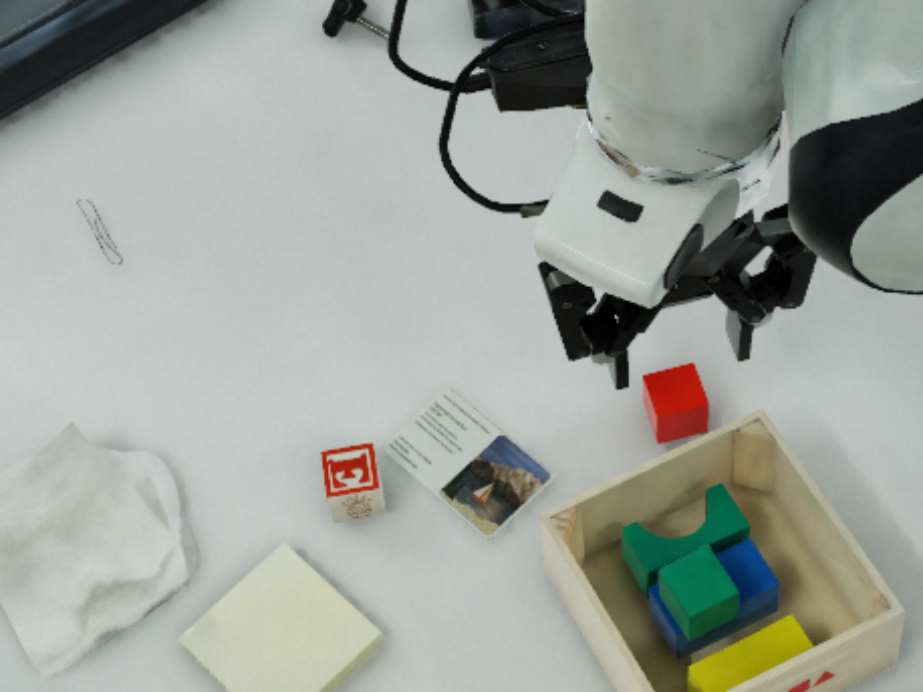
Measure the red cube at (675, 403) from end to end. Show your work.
Physical size ≈ 4.0 cm
Edge pixels: (667, 369), (684, 437)
Size in pixels = √((684 - 667)² + (437 - 369)²) = 70 px
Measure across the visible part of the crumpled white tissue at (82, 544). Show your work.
Physical size ≈ 10.8 cm
Edge pixels: (22, 459), (136, 621)
Size in pixels = √((136 - 22)² + (621 - 459)²) = 198 px
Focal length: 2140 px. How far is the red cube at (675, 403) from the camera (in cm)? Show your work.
Depth = focal length · physical size / size in pixels = 2140 · 4.0 / 70 = 122.3 cm
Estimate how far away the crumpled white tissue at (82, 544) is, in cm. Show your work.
Depth = focal length · physical size / size in pixels = 2140 · 10.8 / 198 = 116.7 cm
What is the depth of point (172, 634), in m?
1.148
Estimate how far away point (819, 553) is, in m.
1.119
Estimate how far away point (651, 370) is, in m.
1.215
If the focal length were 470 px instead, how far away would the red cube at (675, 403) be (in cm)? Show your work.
Depth = focal length · physical size / size in pixels = 470 · 4.0 / 70 = 26.9 cm
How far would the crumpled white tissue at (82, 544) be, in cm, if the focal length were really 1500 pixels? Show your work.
Depth = focal length · physical size / size in pixels = 1500 · 10.8 / 198 = 81.8 cm
